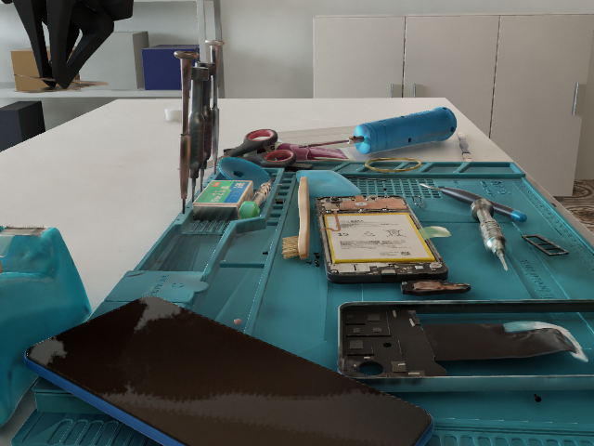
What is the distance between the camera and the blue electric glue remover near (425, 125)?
74.3 cm
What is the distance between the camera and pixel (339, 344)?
30.6 cm
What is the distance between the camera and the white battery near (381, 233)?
44.9 cm
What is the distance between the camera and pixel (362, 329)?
33.0 cm
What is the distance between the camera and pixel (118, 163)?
70.3 cm
